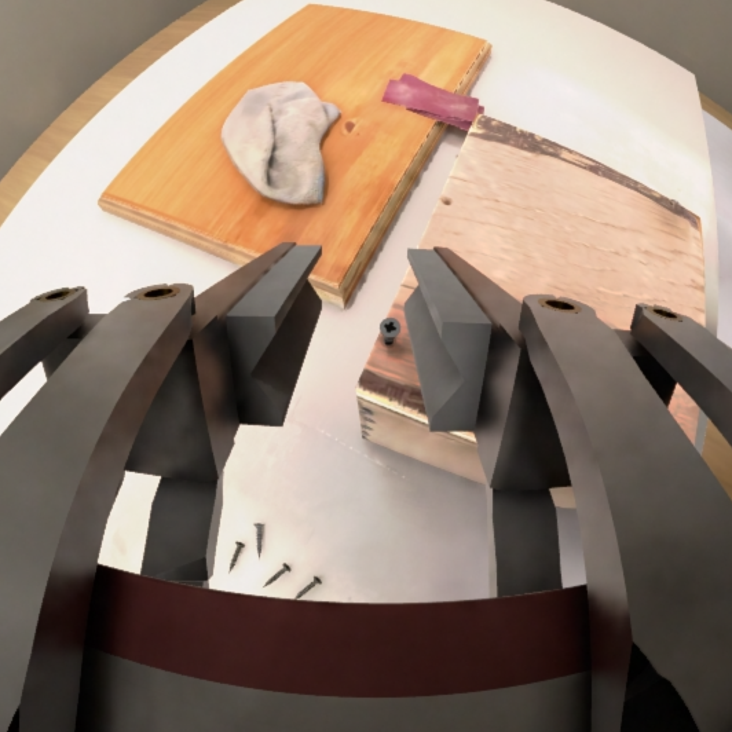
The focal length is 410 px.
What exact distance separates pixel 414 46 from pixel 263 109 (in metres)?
0.221

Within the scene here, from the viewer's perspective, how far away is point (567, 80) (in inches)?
16.50

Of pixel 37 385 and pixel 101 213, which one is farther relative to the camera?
pixel 101 213

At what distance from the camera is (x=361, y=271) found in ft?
1.032

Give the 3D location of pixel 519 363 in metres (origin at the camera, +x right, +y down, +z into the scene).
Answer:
(0.019, 0.000, 0.048)

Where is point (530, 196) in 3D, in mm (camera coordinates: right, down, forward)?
(79, -81, 175)

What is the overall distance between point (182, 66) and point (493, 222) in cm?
54.2

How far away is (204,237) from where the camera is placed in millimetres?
318

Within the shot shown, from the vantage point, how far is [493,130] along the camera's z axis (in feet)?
0.619

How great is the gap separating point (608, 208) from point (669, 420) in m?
0.199

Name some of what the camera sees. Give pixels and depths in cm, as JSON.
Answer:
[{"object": "purple sandpaper sheets", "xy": [427, 102], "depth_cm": 35.5}, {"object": "grey cloth rag", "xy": [270, 149], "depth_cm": 32.2}]

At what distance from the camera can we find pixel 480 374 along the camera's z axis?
0.204ft

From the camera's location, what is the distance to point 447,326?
0.059 m

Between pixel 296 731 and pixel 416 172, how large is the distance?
0.384 metres

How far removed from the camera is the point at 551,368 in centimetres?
3.5

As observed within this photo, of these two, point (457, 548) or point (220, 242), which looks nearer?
point (457, 548)

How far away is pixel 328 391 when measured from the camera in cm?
29.8

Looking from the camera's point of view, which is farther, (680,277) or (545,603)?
(680,277)
